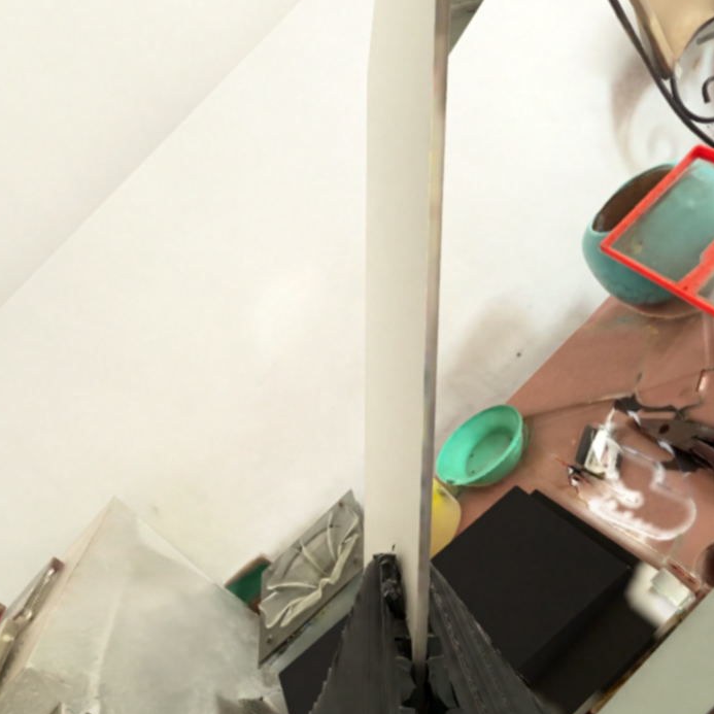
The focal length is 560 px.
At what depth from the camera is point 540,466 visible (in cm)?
61.1

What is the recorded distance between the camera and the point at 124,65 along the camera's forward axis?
0.738m

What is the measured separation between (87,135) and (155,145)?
0.279ft

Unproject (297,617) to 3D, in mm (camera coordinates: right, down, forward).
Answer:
(-67, 291, 625)

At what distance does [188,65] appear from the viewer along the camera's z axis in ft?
2.475

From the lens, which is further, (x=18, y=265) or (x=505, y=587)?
(x=18, y=265)

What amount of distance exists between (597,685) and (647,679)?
0.109 feet

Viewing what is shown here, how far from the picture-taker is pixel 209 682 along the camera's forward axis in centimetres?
58.5

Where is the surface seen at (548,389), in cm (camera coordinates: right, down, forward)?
(24.1, 4.2, 70.7)

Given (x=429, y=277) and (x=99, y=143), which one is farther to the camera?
(x=99, y=143)

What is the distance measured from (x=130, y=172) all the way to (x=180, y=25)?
0.204m

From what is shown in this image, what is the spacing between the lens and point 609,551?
45.6 centimetres

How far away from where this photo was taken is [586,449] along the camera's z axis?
564mm

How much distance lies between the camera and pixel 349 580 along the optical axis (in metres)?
0.607

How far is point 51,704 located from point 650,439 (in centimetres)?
54.3

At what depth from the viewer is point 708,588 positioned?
390 millimetres

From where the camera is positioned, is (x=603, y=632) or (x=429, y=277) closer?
(x=429, y=277)
